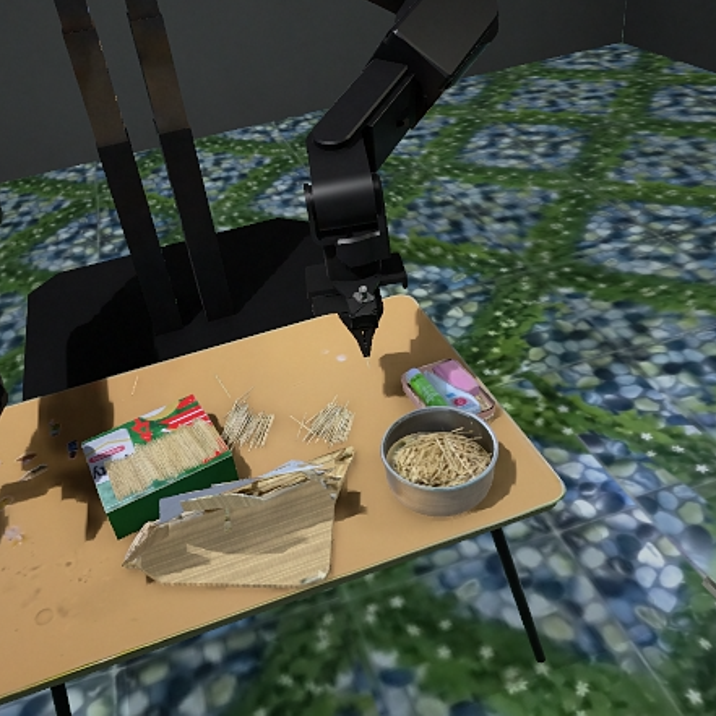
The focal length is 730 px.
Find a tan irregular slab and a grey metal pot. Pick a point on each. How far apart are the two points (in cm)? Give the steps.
Tan irregular slab: at (299, 504), depth ≈ 74.3 cm
Grey metal pot: at (447, 416), depth ≈ 77.8 cm
Gap in the image plane ≈ 17.7 cm
Depth gap = 77.8 - 74.3 = 3.5 cm
Total distance = √(gap in the image plane² + depth gap²) = √(17.7² + 3.5²) = 18.0 cm
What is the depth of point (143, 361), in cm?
123.8
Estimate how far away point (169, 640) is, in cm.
64.8
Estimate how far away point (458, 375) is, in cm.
85.3
